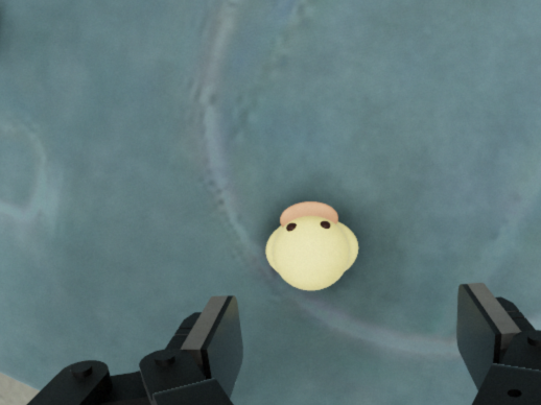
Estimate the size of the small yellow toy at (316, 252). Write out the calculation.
Real span ~ 3.3 cm
Opposite edges: (280, 216), (341, 276)
Span in the image = sqrt((341 - 280)**2 + (276 - 216)**2) = 86 px
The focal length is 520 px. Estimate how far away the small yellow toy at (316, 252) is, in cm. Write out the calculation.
Depth = focal length * real span / span in the image = 520 * 3.3 / 86 = 20.0 cm
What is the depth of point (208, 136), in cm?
21.0
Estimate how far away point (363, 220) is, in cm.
22.1
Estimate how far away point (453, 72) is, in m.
0.206
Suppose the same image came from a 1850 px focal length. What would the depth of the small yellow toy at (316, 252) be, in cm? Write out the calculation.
Depth = focal length * real span / span in the image = 1850 * 3.3 / 86 = 71.0 cm
